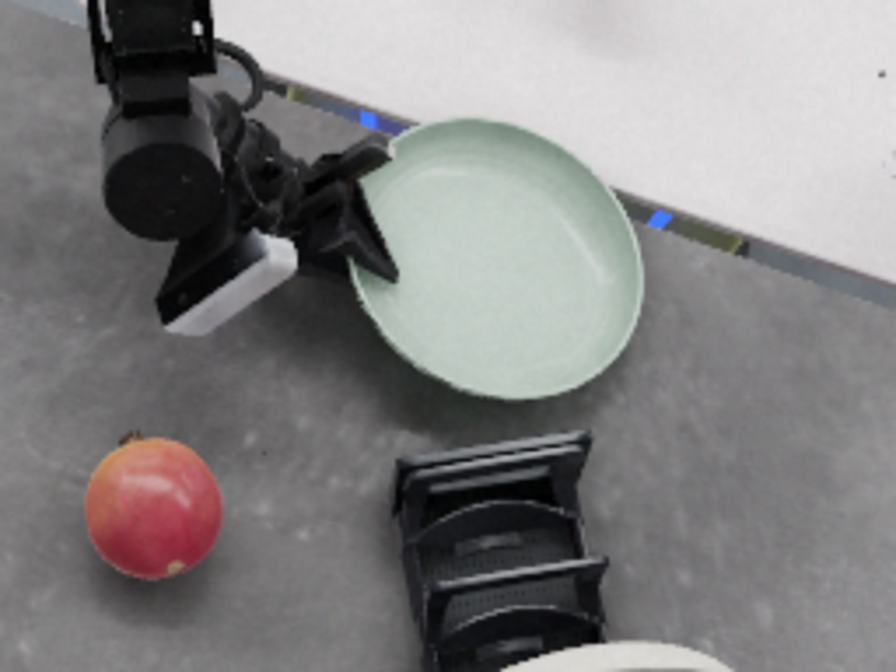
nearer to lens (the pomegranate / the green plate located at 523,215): pomegranate
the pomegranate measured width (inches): 3.0
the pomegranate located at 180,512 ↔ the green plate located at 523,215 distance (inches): 12.2
